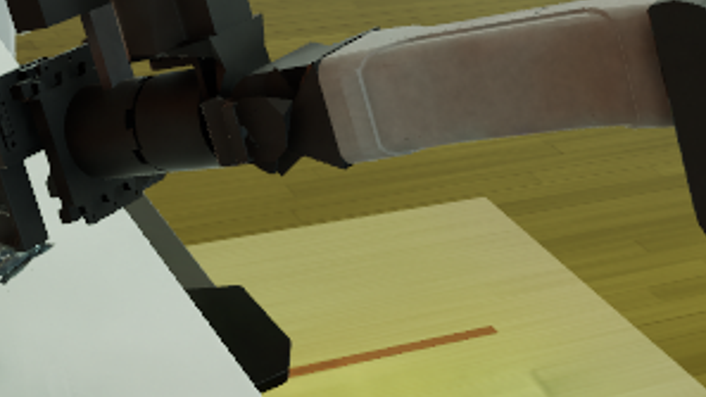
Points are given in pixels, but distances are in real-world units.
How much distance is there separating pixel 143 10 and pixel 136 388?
1.153ft

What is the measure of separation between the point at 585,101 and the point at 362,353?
1995mm

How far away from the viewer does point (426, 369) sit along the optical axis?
2580 mm

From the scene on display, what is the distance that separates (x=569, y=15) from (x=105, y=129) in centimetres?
28.6

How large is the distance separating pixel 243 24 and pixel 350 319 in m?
1.969

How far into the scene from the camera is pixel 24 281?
44.10 inches

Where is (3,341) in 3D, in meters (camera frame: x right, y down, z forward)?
(-0.258, 0.105, 1.046)

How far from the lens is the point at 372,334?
8.750 ft

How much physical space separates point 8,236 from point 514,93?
34.7 cm

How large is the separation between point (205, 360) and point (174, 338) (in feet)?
0.117

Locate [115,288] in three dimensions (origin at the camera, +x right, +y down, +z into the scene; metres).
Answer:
(-0.188, 0.071, 1.122)

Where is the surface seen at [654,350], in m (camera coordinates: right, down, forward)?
(0.564, 0.284, 2.699)

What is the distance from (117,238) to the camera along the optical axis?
46.90 inches

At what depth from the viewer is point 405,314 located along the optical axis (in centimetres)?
273.5

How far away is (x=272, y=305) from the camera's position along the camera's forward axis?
107.28 inches

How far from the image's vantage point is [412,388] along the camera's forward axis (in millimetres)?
2524

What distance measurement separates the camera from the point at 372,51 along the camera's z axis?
0.692m

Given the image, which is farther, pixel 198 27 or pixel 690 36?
pixel 198 27

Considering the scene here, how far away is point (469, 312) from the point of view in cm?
276.2
